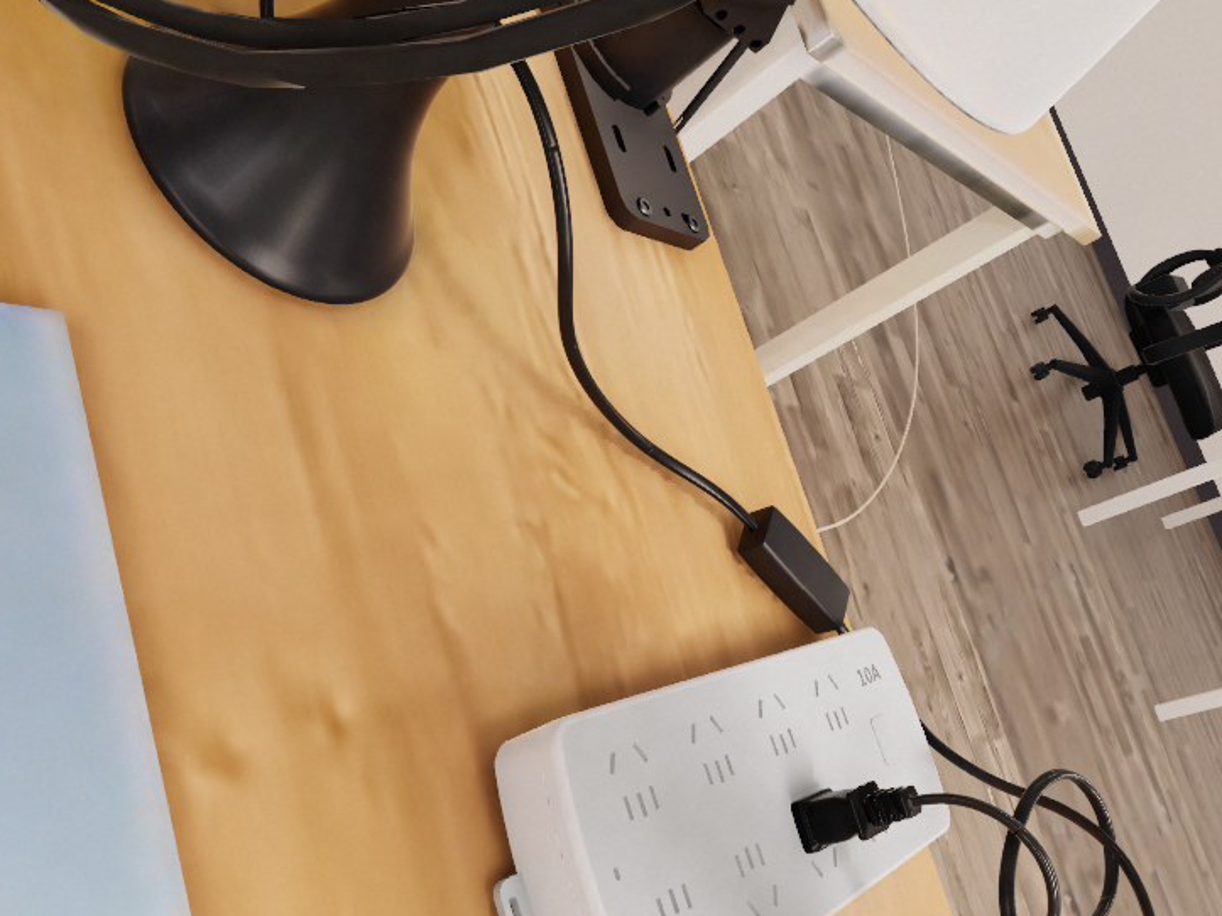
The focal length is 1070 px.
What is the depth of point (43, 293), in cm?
27.2
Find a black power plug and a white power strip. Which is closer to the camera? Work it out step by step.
Black power plug: pixel (837, 823), depth ≈ 36.6 cm
White power strip: pixel (665, 790), depth ≈ 33.0 cm
Depths: 33.0 < 36.6
Closer: white power strip
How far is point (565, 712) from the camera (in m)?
0.36
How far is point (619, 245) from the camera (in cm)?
49.0
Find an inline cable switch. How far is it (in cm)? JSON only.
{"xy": [800, 594], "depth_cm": 47.0}
